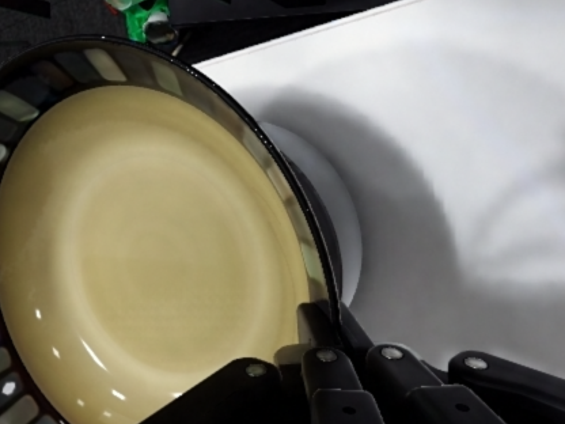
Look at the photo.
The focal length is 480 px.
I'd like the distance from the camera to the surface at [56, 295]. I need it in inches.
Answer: 9.7 inches
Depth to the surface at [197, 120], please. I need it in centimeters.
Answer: 18.8 centimeters
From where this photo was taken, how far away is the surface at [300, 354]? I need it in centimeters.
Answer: 13.7 centimeters
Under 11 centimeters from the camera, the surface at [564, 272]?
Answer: no
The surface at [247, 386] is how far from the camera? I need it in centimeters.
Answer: 10.9 centimeters
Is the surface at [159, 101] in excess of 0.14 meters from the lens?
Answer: yes
